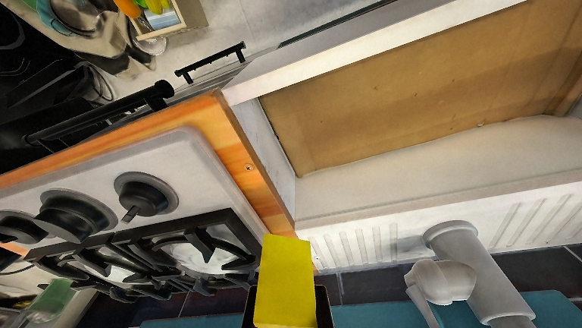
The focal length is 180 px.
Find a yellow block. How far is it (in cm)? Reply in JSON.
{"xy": [283, 258], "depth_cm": 9.7}
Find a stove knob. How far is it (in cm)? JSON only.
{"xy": [151, 199], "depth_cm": 14.2}
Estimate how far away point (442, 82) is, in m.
0.192
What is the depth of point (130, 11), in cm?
41.3
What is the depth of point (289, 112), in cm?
21.2
